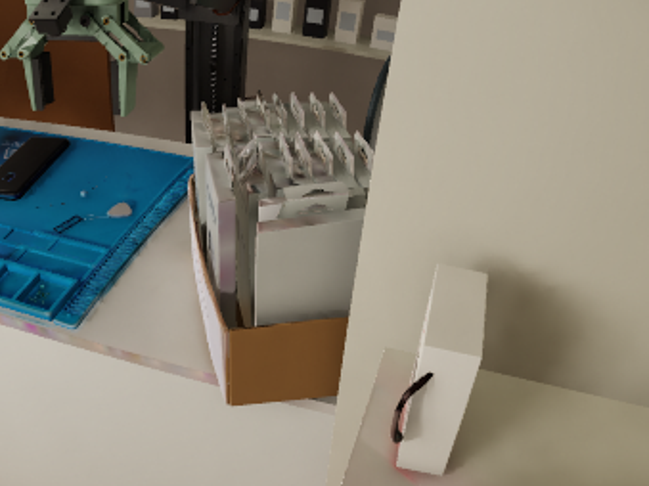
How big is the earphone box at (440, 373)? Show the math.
Real size ≈ 12.6 cm
Endpoints: (413, 470), (471, 270)
Apparent size = sqrt((471 - 413)^2 + (470 - 270)^2) = 208 px
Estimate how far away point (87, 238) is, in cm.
65.4
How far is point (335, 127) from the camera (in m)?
0.55
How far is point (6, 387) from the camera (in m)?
0.65
